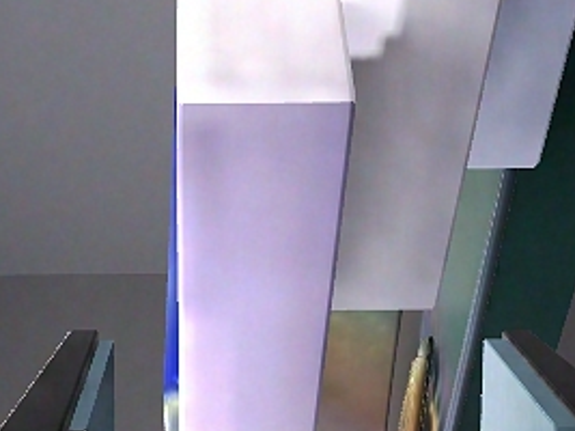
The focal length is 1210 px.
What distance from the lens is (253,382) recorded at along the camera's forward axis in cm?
25.8

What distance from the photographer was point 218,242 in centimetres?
22.5

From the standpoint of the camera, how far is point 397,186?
0.851 feet

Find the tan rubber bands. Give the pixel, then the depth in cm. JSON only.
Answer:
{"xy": [418, 371], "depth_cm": 45.6}

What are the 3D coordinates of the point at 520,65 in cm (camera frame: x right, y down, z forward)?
(5.5, -3.6, 28.9)

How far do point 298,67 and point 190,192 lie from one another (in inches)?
1.17

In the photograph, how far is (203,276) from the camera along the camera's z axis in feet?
0.762

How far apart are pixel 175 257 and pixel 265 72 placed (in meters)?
0.389

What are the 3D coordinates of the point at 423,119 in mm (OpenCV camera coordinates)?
(27, -19, 246)

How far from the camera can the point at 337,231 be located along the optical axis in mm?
226

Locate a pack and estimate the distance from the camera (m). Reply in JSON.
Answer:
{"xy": [263, 63], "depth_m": 0.208}

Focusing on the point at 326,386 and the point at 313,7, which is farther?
the point at 326,386

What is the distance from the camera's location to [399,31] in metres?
0.229

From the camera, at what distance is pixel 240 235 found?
224 mm

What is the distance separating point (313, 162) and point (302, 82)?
0.015m

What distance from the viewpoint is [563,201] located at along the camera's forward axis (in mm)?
366
